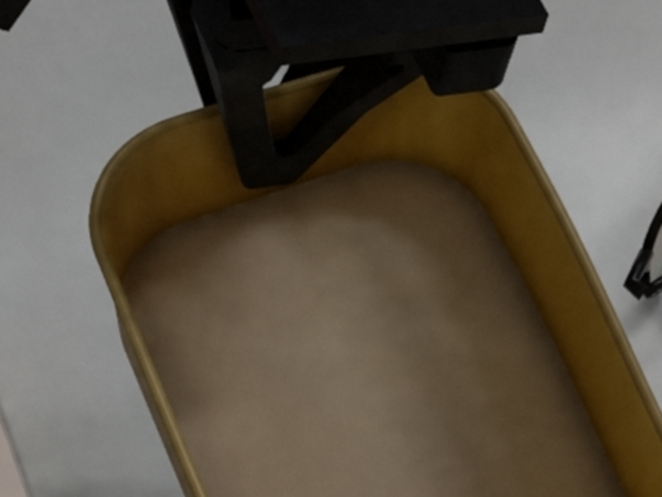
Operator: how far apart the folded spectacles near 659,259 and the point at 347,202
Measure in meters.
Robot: About 0.126 meters
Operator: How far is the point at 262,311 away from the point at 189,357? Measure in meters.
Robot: About 0.023 meters
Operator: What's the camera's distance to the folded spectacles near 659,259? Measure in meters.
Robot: About 0.796 meters
